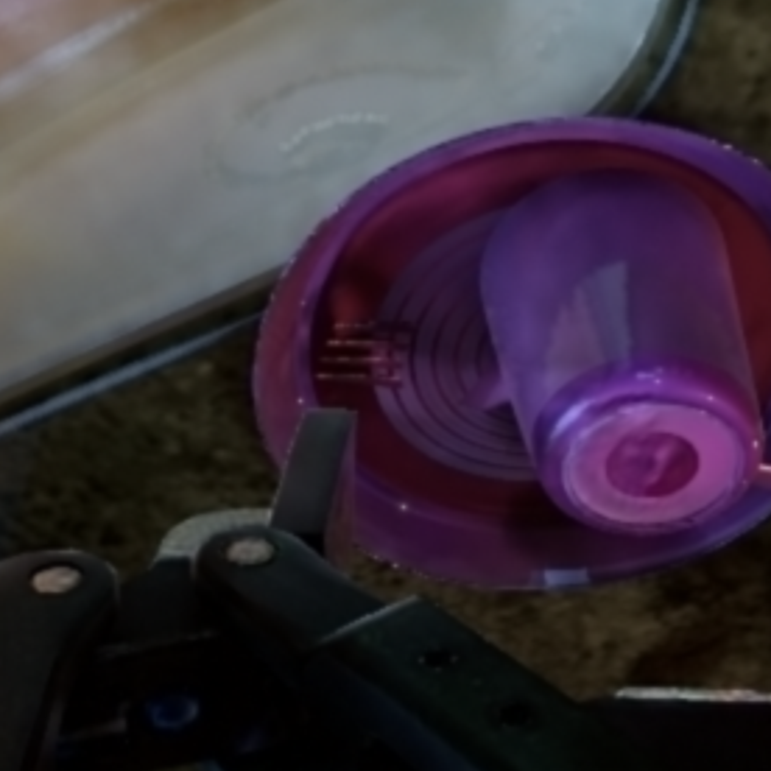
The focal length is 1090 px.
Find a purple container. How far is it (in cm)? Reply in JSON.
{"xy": [627, 305], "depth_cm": 26.8}
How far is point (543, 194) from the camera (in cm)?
31.0
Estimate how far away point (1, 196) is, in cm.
47.7
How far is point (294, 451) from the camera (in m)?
0.143
